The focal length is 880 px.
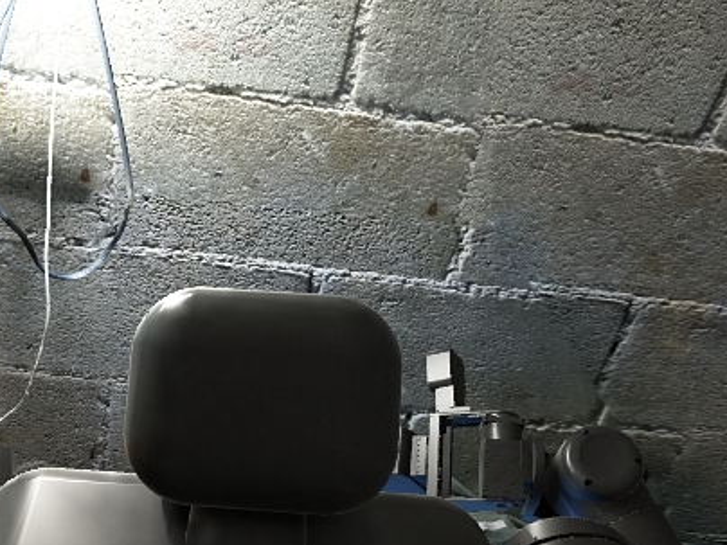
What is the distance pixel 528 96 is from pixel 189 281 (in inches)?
17.66

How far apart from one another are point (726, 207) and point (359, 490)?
80.9cm

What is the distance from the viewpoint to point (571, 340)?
3.919ft

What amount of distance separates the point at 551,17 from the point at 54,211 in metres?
0.591

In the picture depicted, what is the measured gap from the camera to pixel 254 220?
1.045m

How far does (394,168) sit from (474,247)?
0.150 metres

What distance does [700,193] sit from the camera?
1.095 metres

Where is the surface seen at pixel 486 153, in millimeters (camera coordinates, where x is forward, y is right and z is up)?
(1035, 137, 134)

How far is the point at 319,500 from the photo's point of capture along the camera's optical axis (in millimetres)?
445

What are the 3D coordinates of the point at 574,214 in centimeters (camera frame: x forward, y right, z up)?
(109.2, 24.7, 6.7)

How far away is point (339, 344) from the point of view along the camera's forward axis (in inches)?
17.66

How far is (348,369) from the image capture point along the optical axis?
0.446 metres

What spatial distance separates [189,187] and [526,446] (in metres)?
0.469

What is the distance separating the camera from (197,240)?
1.050 metres

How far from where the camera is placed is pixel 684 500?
1.380 meters

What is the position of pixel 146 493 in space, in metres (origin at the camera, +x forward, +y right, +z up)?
(0.528, -0.135, -0.138)

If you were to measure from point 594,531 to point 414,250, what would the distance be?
0.544 m

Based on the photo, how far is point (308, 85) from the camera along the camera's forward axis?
3.173ft

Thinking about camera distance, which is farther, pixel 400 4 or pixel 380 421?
pixel 400 4
